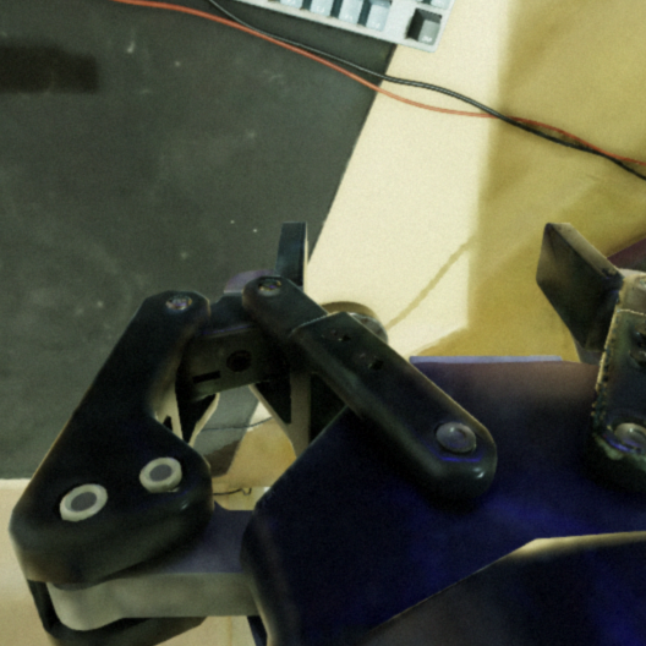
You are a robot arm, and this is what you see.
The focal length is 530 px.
**Estimate the distance between the camera and the point at (311, 160). Use a full sentence.**
Relative to the camera, the point at (311, 160) sits at a depth of 43.1 cm.

**Estimate the distance between the camera and the point at (89, 488). Use a full sentence.**
Relative to the camera, the point at (89, 488) sits at a depth of 7.6 cm.

**Estimate the distance between the camera and the point at (404, 67). Use a full sentence.**
Relative to the camera, the point at (404, 67) sits at a depth of 38.2 cm.

**Estimate the distance between the camera and the black cable at (614, 160). Use a full sentence.**
Relative to the camera, the black cable at (614, 160) sits at a depth of 47.8 cm.

**Estimate the distance between the camera and the point at (390, 432). Use a full sentence.**
Relative to the camera, the point at (390, 432) sits at a depth of 8.1 cm.

**Estimate the distance between the camera and the point at (3, 399). Use a full sentence.**
Relative to the camera, the point at (3, 399) sits at a depth of 56.3 cm.

